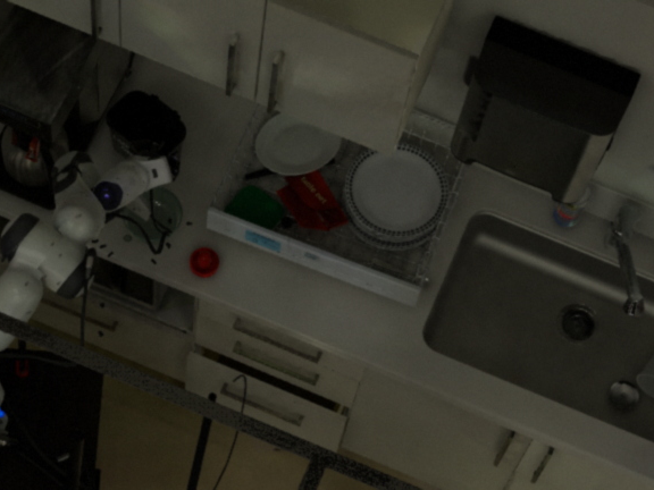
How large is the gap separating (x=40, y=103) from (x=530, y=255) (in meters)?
1.376

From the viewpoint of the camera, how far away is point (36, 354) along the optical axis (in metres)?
4.667

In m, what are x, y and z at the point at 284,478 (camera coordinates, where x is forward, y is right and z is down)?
(5.502, -0.121, 0.663)

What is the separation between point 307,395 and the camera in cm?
546.7

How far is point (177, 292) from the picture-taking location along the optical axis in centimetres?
522.1

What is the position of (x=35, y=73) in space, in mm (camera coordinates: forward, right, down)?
(4507, -677, -400)

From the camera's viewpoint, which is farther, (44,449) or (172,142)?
(172,142)

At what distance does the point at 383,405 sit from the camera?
504.0cm

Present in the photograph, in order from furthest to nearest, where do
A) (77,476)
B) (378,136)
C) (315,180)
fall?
1. (315,180)
2. (378,136)
3. (77,476)

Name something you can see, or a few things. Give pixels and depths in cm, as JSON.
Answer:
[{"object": "white plate", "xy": [390, 195], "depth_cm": 488.4}, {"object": "cabinet door", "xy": [315, 47], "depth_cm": 416.9}, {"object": "white wire dish rack", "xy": [287, 248], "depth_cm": 475.8}]

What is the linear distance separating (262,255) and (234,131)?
1.171 ft

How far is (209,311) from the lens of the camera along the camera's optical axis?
16.200 ft

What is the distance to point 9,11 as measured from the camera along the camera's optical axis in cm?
475.7

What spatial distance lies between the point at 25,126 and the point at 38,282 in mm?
560

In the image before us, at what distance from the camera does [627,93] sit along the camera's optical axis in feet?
14.150

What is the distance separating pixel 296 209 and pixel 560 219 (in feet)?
2.212

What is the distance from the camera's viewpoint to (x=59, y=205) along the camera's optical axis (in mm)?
4209

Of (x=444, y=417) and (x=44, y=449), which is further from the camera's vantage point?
(x=444, y=417)
